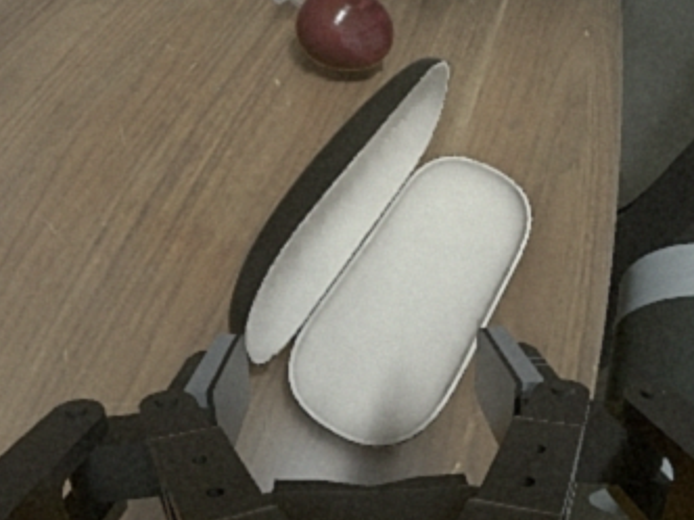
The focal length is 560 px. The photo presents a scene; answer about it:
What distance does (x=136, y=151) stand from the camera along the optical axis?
0.283 m

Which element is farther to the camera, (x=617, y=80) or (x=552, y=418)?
(x=617, y=80)

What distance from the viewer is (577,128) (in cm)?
35.0

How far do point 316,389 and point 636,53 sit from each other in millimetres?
1094

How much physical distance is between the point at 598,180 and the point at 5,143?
0.360 metres

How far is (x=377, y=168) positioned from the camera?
0.276m

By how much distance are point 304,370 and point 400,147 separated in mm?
125

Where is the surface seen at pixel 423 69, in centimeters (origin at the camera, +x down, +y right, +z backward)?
(-8.1, 3.2, -22.8)

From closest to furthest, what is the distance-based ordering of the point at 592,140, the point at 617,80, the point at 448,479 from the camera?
the point at 448,479, the point at 592,140, the point at 617,80

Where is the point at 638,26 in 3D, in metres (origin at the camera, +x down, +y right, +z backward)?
(-0.464, 0.587, -0.949)

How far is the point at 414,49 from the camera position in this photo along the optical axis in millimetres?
358

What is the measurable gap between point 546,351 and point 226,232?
170 mm

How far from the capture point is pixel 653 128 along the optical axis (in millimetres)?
1131

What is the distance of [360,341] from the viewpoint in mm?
252

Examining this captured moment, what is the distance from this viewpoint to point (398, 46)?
0.356 m

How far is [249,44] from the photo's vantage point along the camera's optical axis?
33.4 centimetres

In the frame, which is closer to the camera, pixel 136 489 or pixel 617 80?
pixel 136 489
